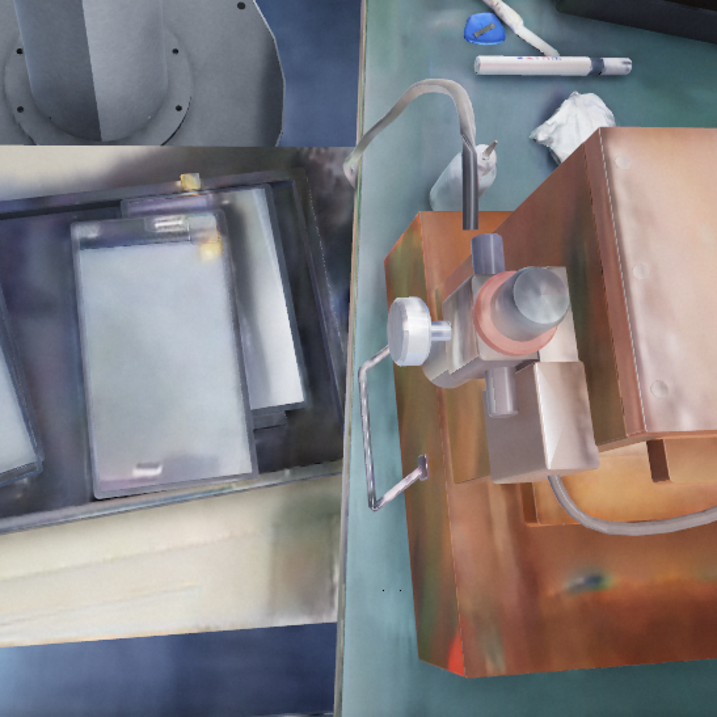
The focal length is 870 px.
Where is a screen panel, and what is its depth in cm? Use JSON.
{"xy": [190, 375], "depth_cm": 84.5}
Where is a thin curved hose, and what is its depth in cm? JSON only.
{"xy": [460, 96], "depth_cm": 47.1}
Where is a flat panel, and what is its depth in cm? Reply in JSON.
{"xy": [252, 261], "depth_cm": 88.6}
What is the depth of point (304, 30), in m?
1.651
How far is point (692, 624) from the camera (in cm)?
59.6
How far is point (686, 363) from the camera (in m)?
0.371
